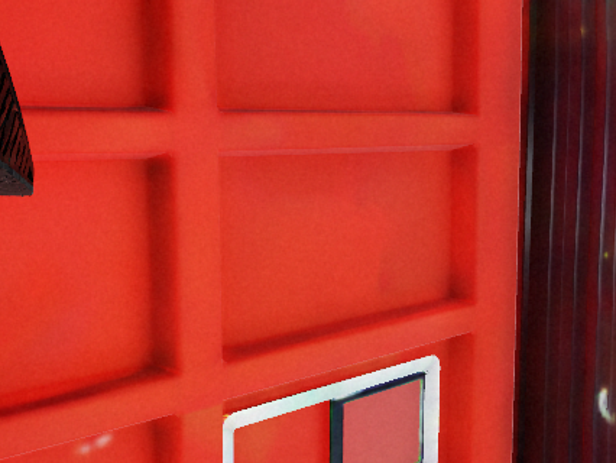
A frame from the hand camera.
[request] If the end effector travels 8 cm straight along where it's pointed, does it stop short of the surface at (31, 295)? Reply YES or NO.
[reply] NO
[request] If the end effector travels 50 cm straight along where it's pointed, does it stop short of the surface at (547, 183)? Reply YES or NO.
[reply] NO
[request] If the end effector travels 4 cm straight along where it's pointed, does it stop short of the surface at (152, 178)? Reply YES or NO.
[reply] YES
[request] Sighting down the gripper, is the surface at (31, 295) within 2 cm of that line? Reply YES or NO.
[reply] NO
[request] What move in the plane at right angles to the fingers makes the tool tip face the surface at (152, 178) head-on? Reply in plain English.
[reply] 0.1 cm to the right and 5.4 cm up, then it's aligned.
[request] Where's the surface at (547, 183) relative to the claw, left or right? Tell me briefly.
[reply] The answer is right.
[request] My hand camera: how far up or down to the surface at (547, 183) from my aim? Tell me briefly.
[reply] A correction of 8.4 cm up.
